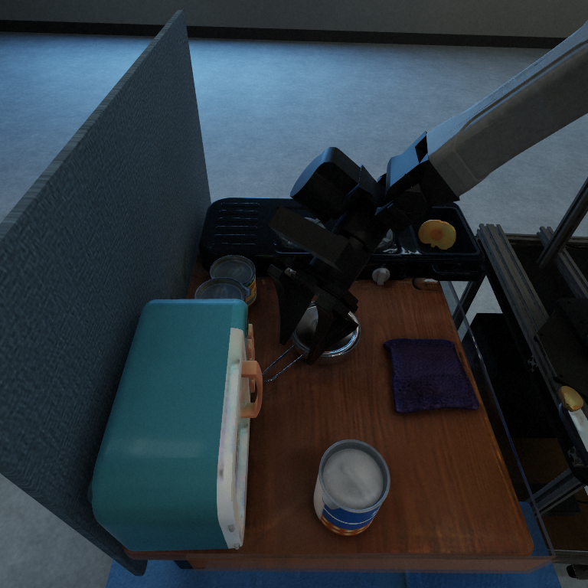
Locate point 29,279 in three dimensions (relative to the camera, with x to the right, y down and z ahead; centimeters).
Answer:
(-16.7, -0.9, 25.4)

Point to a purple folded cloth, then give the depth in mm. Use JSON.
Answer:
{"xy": [420, 377], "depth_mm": 525}

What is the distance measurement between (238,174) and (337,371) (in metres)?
1.90

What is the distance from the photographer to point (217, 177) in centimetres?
220.9

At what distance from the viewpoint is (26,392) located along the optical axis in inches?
9.92

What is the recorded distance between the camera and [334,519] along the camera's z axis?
1.243ft

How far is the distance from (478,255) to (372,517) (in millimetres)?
445

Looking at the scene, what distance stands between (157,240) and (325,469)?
0.34m

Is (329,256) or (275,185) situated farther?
(275,185)

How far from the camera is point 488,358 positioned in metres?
0.86

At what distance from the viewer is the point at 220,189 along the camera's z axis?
2.12 m

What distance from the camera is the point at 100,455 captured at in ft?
1.00

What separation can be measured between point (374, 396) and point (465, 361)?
0.479ft

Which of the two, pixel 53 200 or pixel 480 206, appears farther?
pixel 480 206

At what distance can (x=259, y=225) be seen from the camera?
0.69m

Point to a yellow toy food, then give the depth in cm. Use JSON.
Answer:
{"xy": [431, 231], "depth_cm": 69.9}

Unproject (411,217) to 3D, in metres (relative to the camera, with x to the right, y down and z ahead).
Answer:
(0.123, -0.081, 0.421)

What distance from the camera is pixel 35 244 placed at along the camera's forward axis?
10.24 inches

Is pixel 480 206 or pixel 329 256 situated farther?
pixel 480 206
